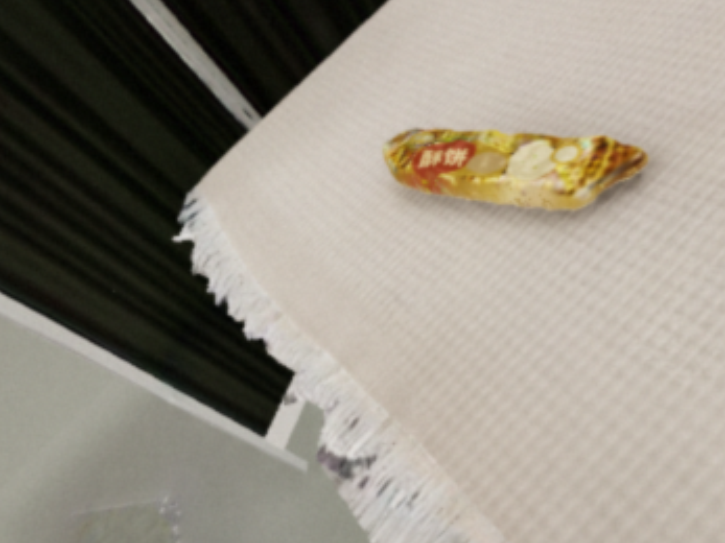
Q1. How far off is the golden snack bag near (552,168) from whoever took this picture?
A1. The image puts the golden snack bag near (552,168) at a depth of 35.9 cm.

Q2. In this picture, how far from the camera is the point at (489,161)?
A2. From the lens, the point at (489,161) is about 39.7 cm away.

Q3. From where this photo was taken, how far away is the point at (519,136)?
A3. The distance from the camera to the point at (519,136) is 39.5 cm.

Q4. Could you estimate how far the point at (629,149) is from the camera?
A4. The point at (629,149) is at a depth of 34.4 cm.

